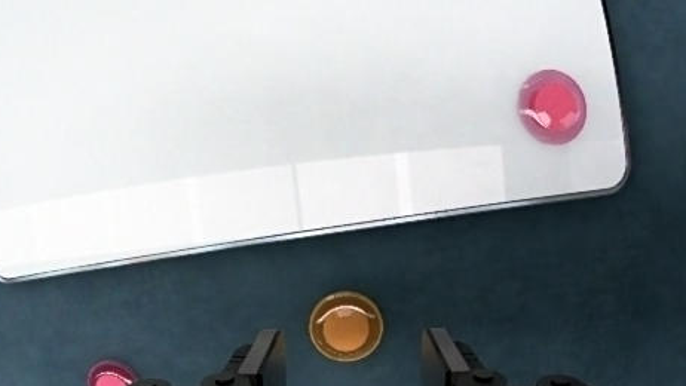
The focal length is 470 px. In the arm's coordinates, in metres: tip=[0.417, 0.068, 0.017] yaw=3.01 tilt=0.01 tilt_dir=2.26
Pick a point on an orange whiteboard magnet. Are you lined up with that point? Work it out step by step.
Orange whiteboard magnet: at (360, 321)
Spot straight below the gripper: (352, 321)
Error right in the picture ≈ 0.003 m
Error up in the picture ≈ -0.001 m
Picture right, in the arm's axes = (cos(yaw), sin(yaw)) = (cos(3.01), sin(3.01)) = (-0.991, 0.131)
Picture up, in the arm's axes = (-sin(yaw), cos(yaw)) = (-0.131, -0.991)
Move = error right · picture right + error up · picture up = 0.003 · (-0.991, 0.131) + (-0.001) · (-0.131, -0.991) = (-0.003, 0.001) m
New position = tip + move = (0.417, 0.068) + (-0.003, 0.001) = (0.414, 0.069) m
Length of the move = √((-0.003)² + 0.001²) = 0.003 m
Lined up (within 0.02 m)? 0.003 < 0.02, so yes
